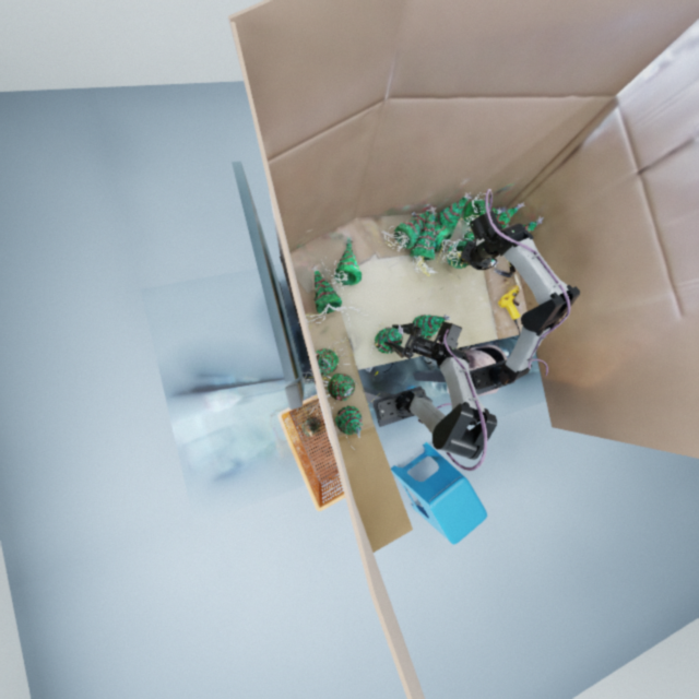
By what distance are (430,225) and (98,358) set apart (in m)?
1.93

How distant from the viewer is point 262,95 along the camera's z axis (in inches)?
16.51

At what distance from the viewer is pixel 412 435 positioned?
1.73m

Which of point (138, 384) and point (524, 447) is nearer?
point (138, 384)

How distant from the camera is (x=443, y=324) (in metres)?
0.79

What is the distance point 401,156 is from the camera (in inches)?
30.62

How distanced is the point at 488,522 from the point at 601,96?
7.333 ft

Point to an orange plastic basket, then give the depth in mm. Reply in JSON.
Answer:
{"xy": [334, 499], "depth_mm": 1318}

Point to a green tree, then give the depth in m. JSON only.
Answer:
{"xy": [422, 253], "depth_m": 0.974}

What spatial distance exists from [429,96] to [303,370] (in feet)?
4.52

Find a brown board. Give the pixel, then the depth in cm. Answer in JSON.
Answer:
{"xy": [498, 288], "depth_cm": 111.3}

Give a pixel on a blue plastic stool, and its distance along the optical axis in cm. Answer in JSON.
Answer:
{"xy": [449, 500], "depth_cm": 125.7}

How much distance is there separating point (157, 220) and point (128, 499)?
1.69m

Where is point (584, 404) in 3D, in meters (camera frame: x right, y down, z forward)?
(0.904, 0.212, 0.954)

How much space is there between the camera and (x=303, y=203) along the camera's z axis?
742 millimetres

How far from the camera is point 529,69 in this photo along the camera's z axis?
60.7cm

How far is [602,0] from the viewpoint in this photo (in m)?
0.51

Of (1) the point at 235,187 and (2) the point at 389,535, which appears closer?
(2) the point at 389,535

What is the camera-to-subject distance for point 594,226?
83.6 cm

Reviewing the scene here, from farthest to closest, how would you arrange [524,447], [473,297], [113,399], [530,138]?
[524,447], [113,399], [473,297], [530,138]

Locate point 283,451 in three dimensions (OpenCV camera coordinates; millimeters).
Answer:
(-419, 648, 1576)
